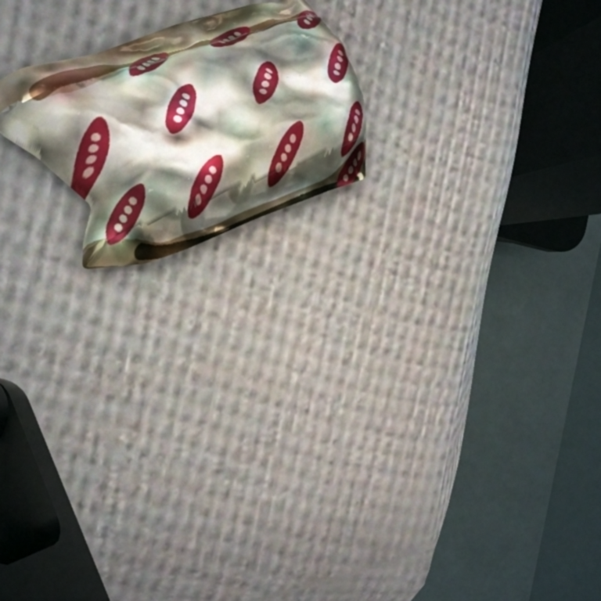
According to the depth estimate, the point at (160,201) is 8.5 in from the camera.
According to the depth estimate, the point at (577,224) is 39.7 in from the camera.
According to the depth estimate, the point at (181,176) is 8.5 in from the camera.
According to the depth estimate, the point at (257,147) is 8.7 in from the camera.
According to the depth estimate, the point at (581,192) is 20.4 in from the camera.
